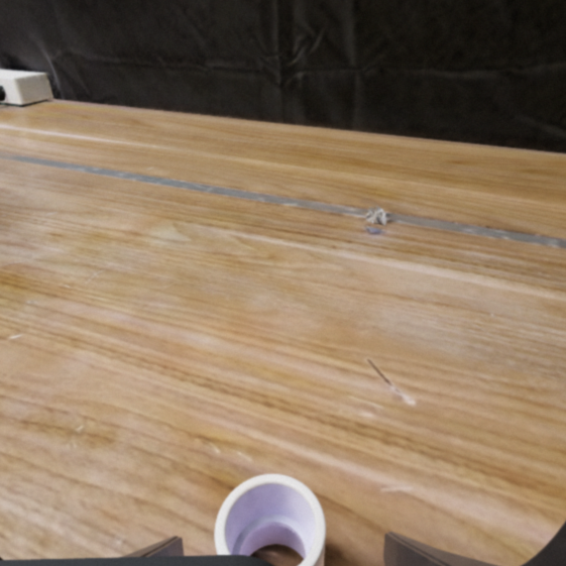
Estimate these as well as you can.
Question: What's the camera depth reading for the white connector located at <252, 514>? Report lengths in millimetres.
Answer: about 150 mm

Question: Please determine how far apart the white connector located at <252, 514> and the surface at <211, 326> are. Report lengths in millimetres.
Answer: about 139 mm

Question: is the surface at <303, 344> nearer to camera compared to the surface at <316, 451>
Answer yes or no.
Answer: no

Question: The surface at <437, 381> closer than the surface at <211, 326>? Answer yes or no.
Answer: yes

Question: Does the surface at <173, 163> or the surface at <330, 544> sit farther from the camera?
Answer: the surface at <173, 163>

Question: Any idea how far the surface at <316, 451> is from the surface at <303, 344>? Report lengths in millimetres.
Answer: about 72 mm

